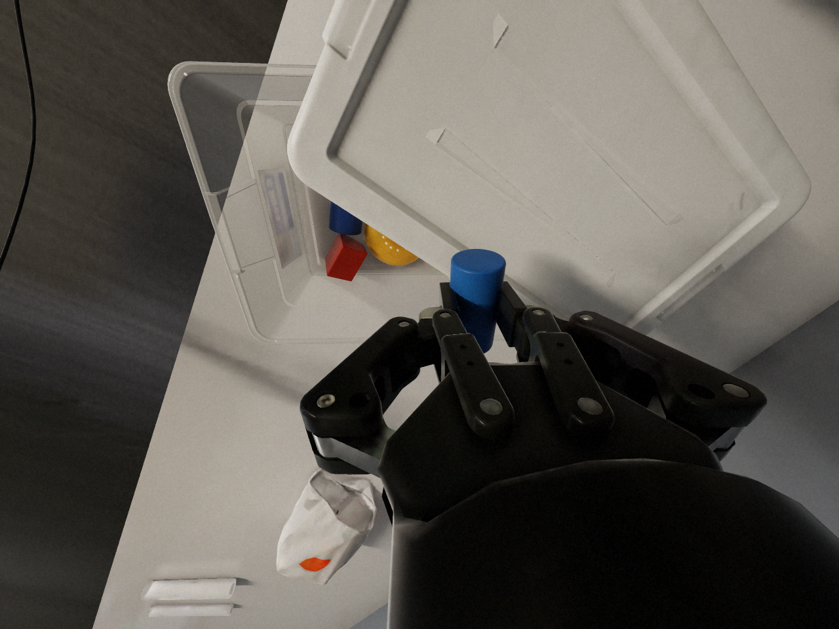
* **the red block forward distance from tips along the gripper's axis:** 14 centimeters.
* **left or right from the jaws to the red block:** Left.
